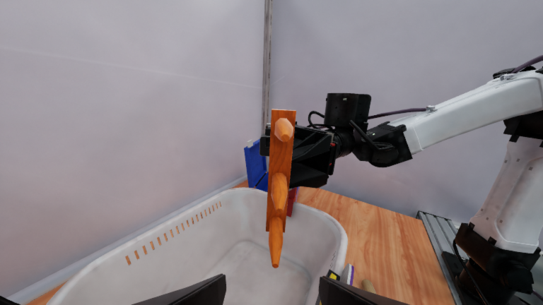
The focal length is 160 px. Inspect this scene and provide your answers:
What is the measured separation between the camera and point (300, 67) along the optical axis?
2.422 feet

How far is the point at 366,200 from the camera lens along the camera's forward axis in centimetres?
72.2

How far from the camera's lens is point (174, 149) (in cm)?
52.0

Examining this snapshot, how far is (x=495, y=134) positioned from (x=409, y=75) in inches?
11.77

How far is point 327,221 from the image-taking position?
338mm

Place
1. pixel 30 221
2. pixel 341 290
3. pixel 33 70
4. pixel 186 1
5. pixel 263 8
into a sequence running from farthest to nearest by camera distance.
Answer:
pixel 263 8 > pixel 186 1 > pixel 30 221 > pixel 33 70 > pixel 341 290

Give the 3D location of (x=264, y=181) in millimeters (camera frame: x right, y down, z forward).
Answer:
(-30, 131, 716)

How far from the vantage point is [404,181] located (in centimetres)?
63.1

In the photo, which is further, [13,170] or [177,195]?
[177,195]

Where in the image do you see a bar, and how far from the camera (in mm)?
(277, 186), 136 mm

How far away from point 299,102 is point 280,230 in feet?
2.33

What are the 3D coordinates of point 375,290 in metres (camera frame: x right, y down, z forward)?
(0.228, 0.302, 0.350)

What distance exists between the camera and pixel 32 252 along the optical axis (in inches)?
12.71

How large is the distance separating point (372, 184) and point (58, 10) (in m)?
1.00

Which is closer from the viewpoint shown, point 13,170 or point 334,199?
point 13,170

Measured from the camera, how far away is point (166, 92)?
1.531 feet

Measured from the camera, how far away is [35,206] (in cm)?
31.5

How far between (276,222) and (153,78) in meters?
0.50
